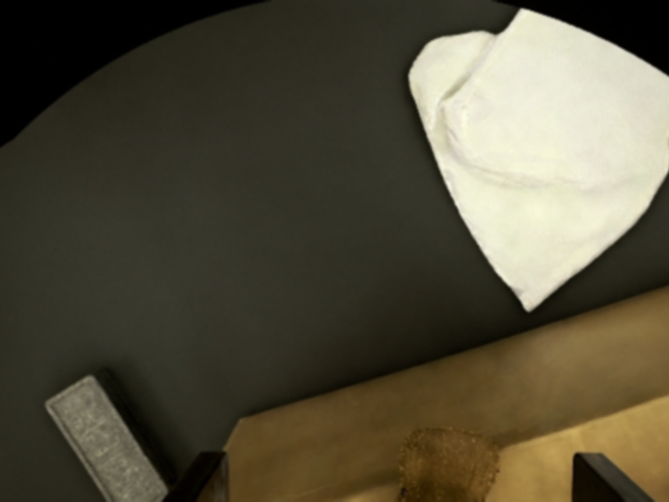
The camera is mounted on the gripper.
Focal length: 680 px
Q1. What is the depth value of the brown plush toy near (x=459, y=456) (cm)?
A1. 31.8 cm

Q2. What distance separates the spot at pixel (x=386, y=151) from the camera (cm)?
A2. 60.3 cm

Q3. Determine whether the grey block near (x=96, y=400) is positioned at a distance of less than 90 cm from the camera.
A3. yes

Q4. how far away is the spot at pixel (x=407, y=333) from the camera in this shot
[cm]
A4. 60.6 cm

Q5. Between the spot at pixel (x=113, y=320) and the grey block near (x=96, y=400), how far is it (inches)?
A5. 2.8 in

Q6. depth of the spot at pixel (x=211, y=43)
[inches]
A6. 23.8 in

